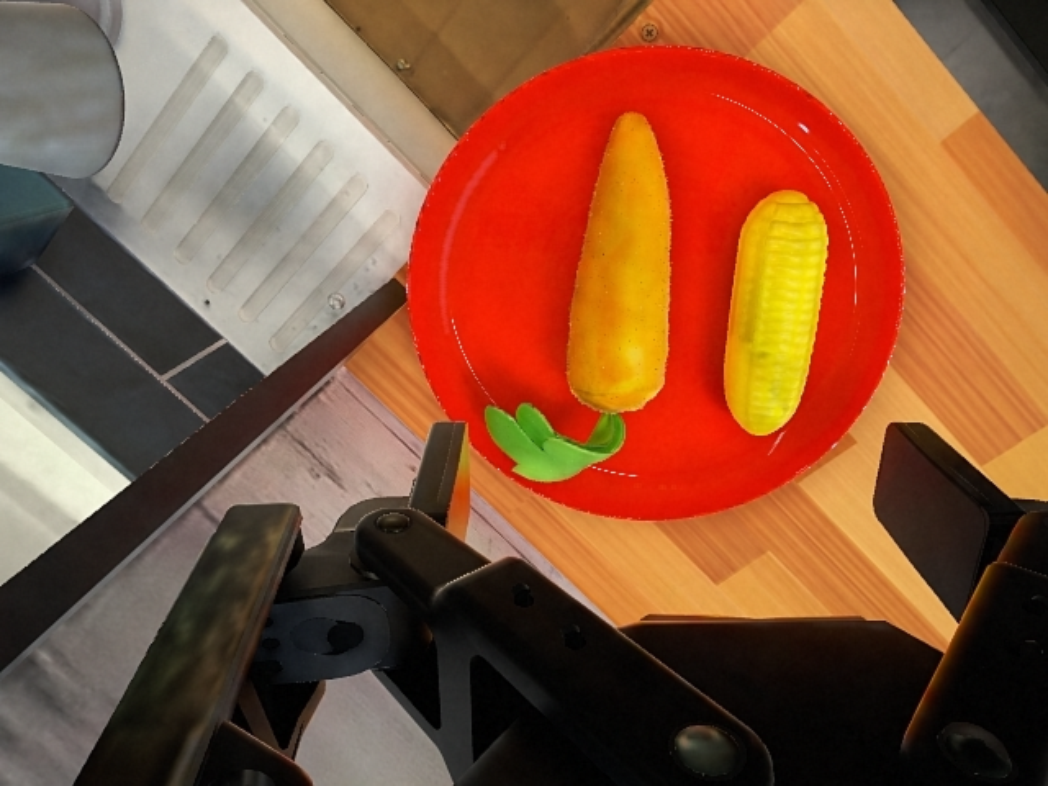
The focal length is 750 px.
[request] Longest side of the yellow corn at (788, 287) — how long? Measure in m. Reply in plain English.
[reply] Looks like 0.090 m.
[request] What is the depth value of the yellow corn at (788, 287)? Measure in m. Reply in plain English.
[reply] Close to 0.258 m.
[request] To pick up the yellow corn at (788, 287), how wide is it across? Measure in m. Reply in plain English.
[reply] I'd say 0.030 m.
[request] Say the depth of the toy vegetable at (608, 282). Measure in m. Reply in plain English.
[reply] Its depth is about 0.265 m.
